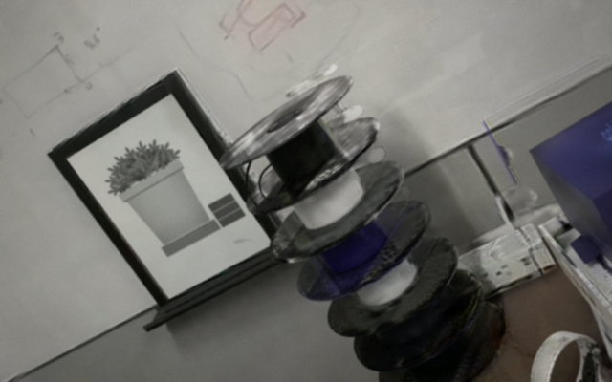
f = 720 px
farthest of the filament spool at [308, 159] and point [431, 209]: Point [431, 209]
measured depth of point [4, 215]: 49.1 inches
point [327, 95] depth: 34.5 inches
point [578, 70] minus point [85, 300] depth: -10.6 inches
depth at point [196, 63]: 43.1 inches
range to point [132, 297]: 50.6 inches
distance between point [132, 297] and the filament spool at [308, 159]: 22.3 inches
